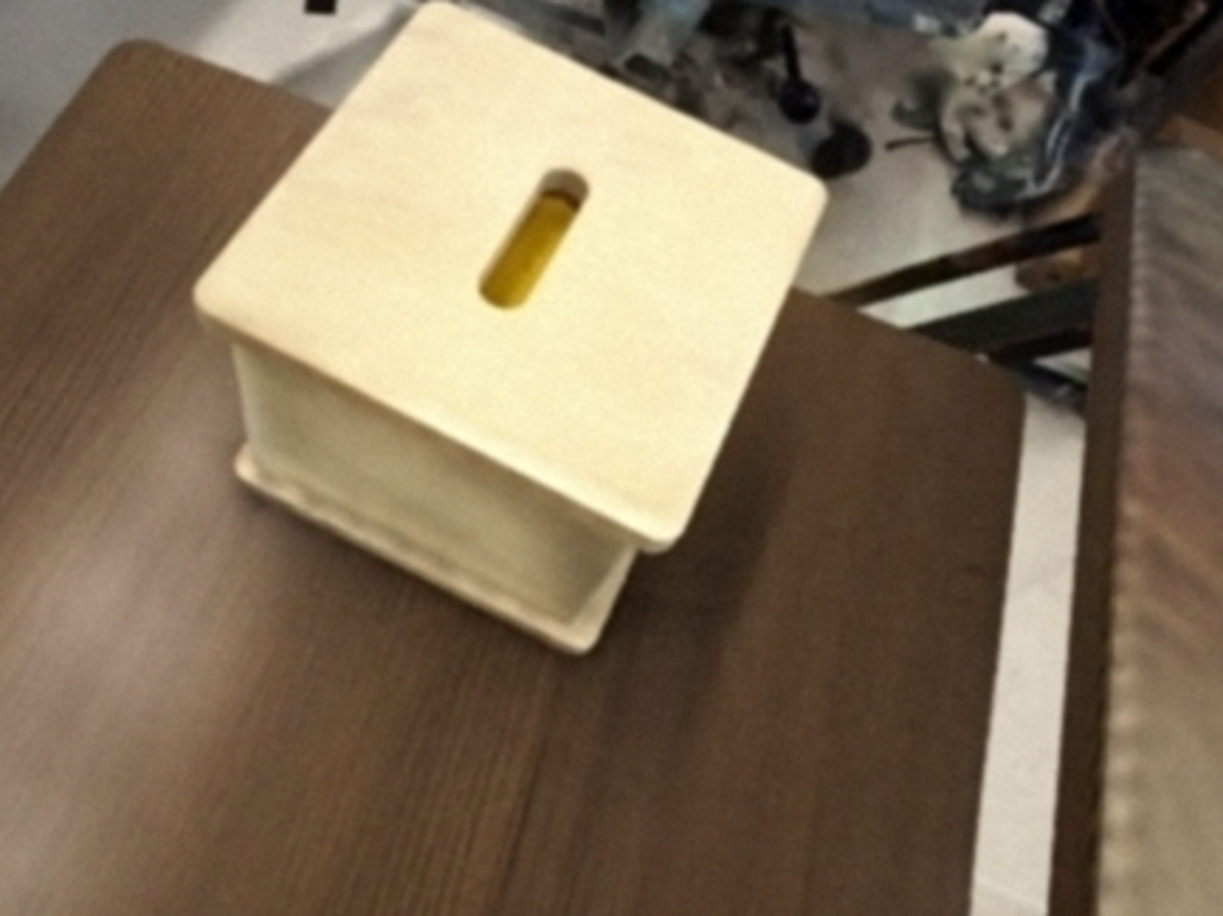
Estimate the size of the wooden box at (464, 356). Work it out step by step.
Real size ~ 18.2 cm
Edge pixels: (368, 548), (605, 76)
Size in pixels = sqrt((605 - 368)**2 + (548 - 76)**2) = 528 px
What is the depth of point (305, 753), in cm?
32.5
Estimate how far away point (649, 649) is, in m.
0.36
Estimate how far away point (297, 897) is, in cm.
30.7
